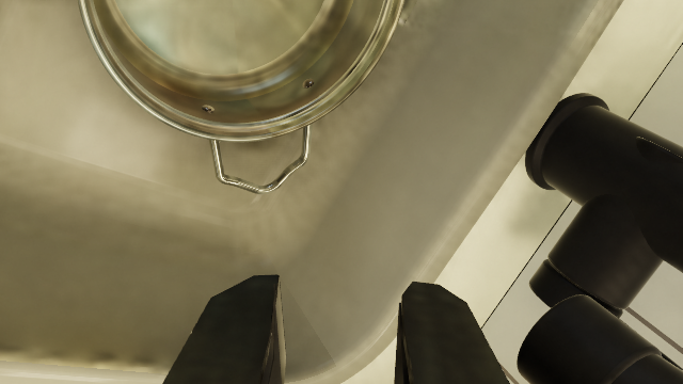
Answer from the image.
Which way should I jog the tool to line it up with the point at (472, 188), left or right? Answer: Right.
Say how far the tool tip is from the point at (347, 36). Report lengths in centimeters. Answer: About 12.5 cm.
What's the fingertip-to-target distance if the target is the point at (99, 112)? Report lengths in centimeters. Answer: About 12.7 cm.
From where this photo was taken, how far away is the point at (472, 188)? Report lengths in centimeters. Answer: About 20.4 cm.
